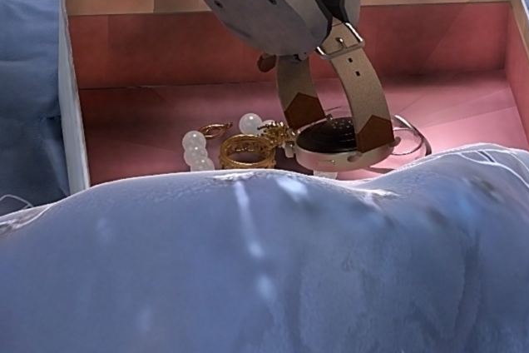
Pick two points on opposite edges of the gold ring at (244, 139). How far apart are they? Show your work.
Physical size ≈ 2.3 cm
Edge pixels: (219, 152), (275, 151)
Apparent size = √((275 − 219)² + (152 − 151)²) = 56 px
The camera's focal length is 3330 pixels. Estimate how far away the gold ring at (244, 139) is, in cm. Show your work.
Distance from the camera = focal length × physical size / apparent size = 3330 × 2.3 / 56 = 136.8 cm
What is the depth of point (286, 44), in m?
1.336
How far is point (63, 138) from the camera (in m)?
1.422
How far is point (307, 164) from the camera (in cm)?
134.4
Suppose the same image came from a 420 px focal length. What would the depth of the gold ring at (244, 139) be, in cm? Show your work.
Distance from the camera = focal length × physical size / apparent size = 420 × 2.3 / 56 = 17.2 cm
